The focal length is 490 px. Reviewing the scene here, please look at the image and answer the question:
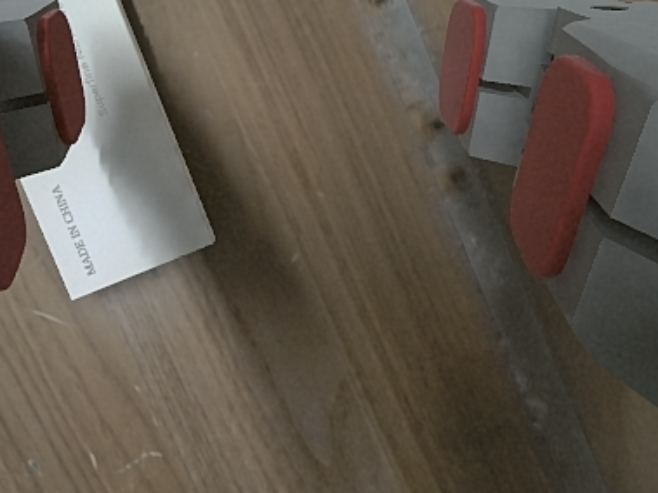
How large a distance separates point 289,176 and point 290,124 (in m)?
0.022

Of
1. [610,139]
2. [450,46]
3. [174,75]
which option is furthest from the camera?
[174,75]

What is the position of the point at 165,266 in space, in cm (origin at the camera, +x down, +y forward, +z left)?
(0.8, 20.0, 6.9)

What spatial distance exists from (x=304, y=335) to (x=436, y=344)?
0.059 meters

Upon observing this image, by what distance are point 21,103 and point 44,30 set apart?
0.68 inches

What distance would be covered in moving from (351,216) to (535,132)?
0.439 ft

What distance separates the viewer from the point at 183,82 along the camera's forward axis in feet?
0.622

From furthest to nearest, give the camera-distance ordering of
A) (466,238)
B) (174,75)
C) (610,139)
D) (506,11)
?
(466,238) > (174,75) > (506,11) > (610,139)

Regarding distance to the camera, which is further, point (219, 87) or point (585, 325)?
point (219, 87)

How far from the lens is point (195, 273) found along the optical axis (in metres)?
0.203

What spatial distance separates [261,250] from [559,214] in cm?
14.9

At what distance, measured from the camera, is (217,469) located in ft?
0.716

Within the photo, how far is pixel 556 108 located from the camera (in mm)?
73

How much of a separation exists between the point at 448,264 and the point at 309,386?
0.080 meters

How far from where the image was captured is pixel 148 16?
0.183 meters

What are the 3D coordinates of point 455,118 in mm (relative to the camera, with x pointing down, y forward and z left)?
(-32, 125, -31)

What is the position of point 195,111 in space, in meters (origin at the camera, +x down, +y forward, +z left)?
(-0.056, 0.192, 0.055)

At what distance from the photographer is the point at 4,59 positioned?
9.1 cm

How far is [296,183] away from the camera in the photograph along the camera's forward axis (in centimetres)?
20.6

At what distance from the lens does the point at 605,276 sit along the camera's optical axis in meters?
0.066

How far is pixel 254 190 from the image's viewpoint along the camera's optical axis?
0.664 feet

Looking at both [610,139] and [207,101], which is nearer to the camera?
[610,139]

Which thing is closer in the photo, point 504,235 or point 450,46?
point 450,46
